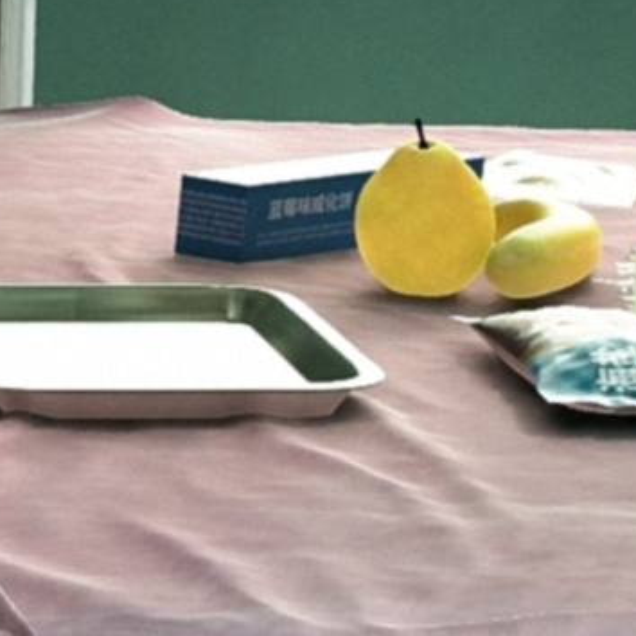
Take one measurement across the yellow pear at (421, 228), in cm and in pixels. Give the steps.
True size ≈ 7.6 cm
Opposite edges: (381, 282), (469, 167)
Size in the image = √((469 - 381)² + (282 - 167)²) = 145 px
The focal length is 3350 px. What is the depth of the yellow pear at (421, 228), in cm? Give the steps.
Distance from the camera = focal length × true size / size in the image = 3350 × 7.6 / 145 = 175.6 cm
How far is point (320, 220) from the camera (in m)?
1.862
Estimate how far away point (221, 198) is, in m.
1.822
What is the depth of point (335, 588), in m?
1.140
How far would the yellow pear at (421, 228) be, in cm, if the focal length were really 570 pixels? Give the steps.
Distance from the camera = focal length × true size / size in the image = 570 × 7.6 / 145 = 29.9 cm
